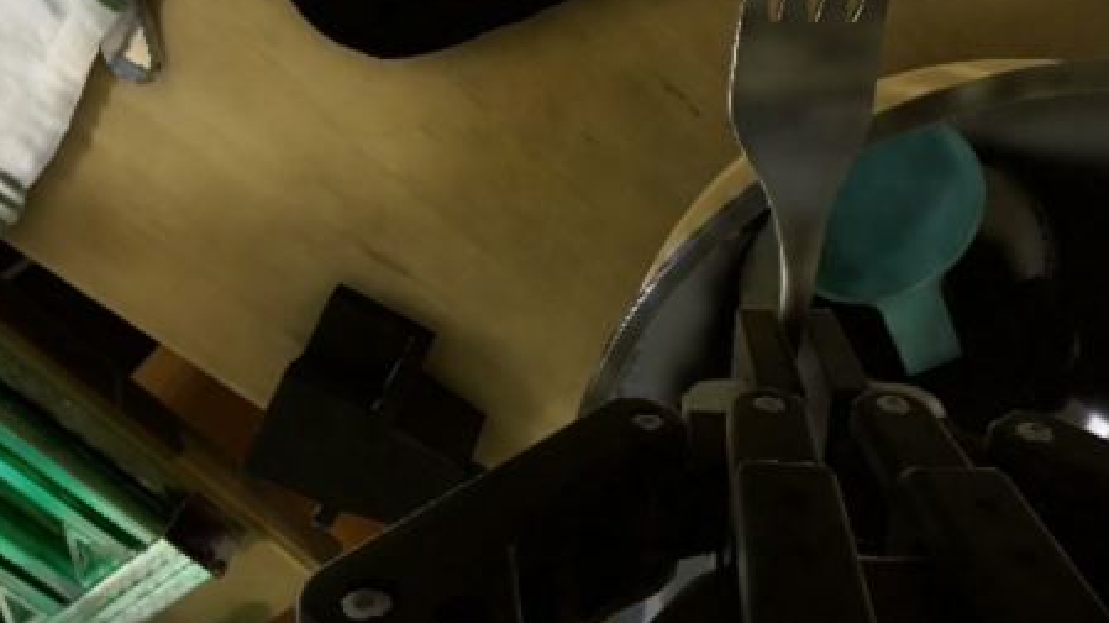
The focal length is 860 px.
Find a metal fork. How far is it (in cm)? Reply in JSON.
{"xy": [801, 92], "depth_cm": 15.4}
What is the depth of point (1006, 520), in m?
0.094
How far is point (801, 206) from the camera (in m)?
0.154
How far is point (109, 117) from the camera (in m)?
0.334
